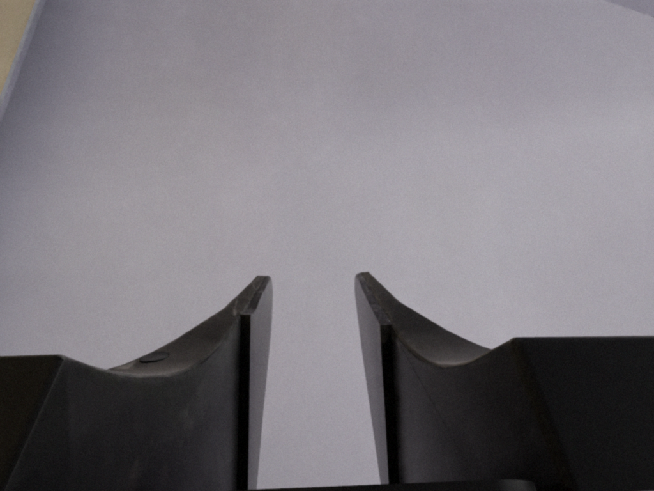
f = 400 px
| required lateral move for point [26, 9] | left |
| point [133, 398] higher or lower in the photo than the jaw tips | lower |
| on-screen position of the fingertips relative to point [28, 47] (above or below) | below |
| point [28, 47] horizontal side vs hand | left |
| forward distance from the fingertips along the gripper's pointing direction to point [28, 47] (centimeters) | 30.5 |
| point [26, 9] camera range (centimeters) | 32.4 |
